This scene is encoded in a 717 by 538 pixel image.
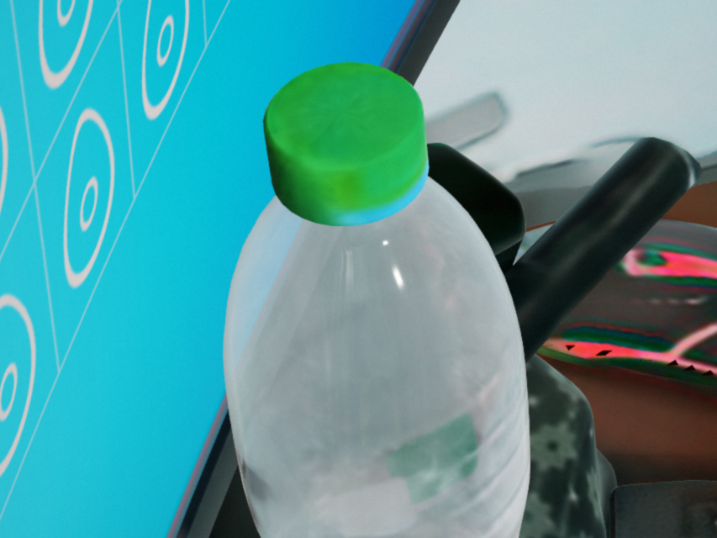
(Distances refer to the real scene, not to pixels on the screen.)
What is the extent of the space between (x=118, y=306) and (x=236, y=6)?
0.075 m

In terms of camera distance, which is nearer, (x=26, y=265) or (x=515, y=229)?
(x=26, y=265)

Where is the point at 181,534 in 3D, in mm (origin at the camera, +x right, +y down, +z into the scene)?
(-40, 60, 540)

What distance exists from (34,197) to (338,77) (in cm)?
10.7

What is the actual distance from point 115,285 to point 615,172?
33.7cm

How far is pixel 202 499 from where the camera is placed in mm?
549

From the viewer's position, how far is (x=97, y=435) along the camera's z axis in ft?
1.485

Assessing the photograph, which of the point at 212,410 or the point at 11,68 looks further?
the point at 212,410

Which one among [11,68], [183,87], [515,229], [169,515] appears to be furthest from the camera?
[515,229]

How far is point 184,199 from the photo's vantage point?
48.2 cm

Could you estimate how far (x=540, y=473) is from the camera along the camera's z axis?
69.4 cm

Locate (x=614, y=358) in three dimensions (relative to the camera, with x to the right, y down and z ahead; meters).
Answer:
(0.087, 0.030, 0.809)

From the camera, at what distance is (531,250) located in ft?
2.387

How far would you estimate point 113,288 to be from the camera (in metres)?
0.443

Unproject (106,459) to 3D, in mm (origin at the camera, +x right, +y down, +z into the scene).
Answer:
(-49, 37, 463)

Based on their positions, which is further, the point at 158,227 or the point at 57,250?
the point at 158,227

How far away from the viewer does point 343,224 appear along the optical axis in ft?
1.537

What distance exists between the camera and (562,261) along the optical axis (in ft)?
2.364

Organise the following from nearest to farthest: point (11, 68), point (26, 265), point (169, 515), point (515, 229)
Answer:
1. point (11, 68)
2. point (26, 265)
3. point (169, 515)
4. point (515, 229)

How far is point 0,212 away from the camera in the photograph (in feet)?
1.202

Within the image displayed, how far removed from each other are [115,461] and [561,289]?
0.268 meters

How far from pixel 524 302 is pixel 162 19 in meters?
0.287

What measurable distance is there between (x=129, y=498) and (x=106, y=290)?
0.066 meters
